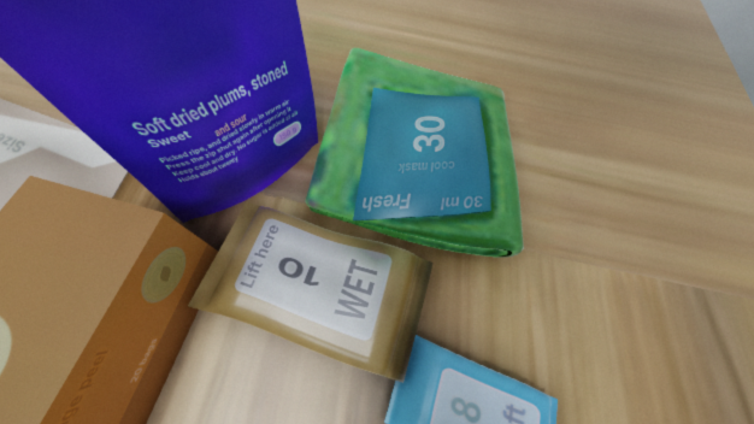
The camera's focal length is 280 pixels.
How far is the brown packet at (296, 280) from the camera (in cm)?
17.2
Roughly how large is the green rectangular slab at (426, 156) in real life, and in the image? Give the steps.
Actual span ≈ 14.3 cm
Edges: (326, 128), (517, 182)
Apparent span = √((517 − 326)² + (182 − 128)²) = 198 px
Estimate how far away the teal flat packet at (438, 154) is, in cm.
20.0
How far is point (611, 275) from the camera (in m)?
0.20
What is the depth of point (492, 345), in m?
0.18
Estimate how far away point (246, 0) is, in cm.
12.5
